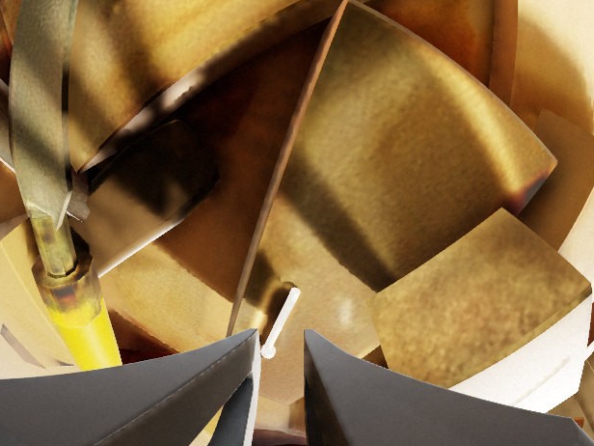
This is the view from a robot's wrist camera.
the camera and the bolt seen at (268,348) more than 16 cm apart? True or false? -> false
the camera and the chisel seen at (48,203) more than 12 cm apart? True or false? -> false
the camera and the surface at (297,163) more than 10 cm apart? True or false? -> false
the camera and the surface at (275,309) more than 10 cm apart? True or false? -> false
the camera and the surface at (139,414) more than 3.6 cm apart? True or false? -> false
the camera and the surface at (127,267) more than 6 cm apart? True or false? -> true
